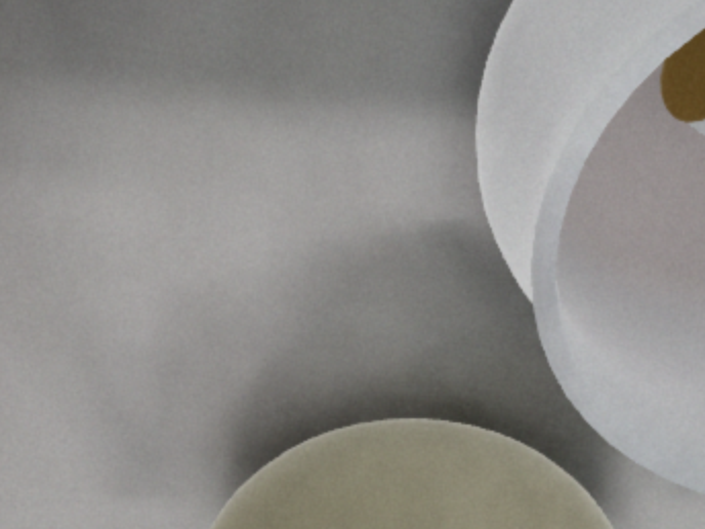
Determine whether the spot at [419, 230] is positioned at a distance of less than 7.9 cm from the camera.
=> no
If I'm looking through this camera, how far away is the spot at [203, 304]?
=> 17.9 cm
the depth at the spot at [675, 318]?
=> 15.6 cm
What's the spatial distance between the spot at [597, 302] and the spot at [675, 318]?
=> 1.3 cm
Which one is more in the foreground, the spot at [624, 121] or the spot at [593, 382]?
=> the spot at [593, 382]
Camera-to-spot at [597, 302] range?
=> 15.3 cm
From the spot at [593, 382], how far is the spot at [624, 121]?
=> 4.9 cm
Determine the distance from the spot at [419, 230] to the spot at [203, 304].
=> 3.9 cm
